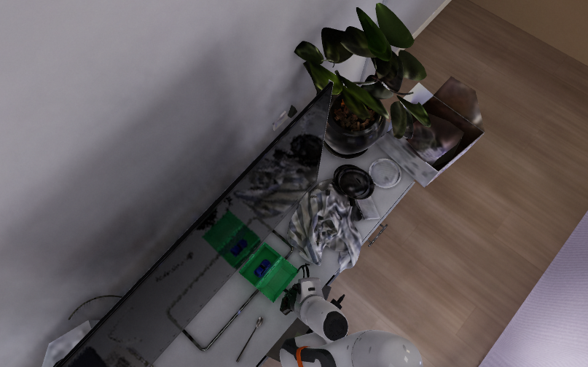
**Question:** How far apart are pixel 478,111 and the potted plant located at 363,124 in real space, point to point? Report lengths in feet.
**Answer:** 1.3 feet

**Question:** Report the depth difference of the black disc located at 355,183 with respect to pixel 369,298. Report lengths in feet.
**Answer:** -1.5 feet

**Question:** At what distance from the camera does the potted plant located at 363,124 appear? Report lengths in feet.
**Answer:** 4.2 feet

